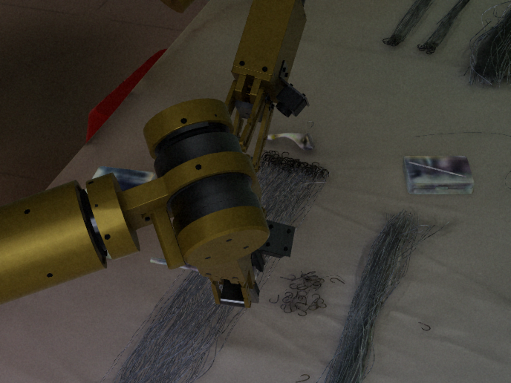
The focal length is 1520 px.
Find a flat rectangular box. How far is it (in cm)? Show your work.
Pixel: (434, 185)
Opposite edges: (404, 174), (472, 174)
Apparent size = 472 - 404 = 68 px
Real size ≈ 7.7 cm
Distance = focal length * real size / apparent size = 1520 * 7.7 / 68 = 172.1 cm
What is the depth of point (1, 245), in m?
1.039
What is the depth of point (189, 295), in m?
1.548
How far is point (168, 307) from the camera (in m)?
1.534
